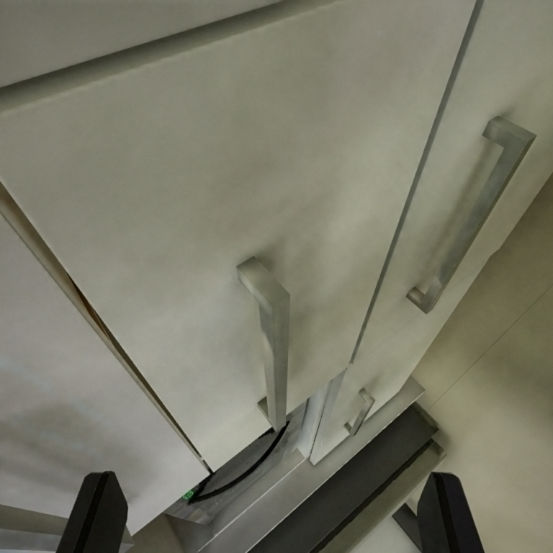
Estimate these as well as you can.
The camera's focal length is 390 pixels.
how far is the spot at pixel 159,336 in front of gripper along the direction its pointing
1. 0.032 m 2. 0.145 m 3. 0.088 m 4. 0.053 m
3

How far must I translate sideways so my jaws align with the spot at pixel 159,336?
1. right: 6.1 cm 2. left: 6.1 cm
2

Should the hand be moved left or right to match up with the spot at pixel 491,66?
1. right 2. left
1

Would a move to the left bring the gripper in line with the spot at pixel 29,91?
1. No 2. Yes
2

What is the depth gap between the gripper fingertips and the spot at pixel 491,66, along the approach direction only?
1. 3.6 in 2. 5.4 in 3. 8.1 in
3

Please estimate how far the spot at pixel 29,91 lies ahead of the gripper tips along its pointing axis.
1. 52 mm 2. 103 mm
1

